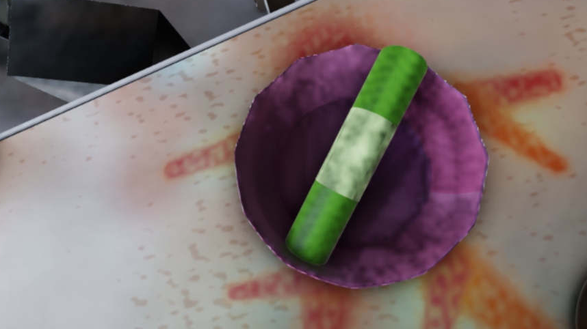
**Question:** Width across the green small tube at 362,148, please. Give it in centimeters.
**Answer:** Approx. 1.4 centimetres.

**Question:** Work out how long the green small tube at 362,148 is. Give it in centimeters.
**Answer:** Approx. 6.5 centimetres.

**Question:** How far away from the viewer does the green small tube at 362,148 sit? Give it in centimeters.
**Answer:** Approx. 6.9 centimetres.

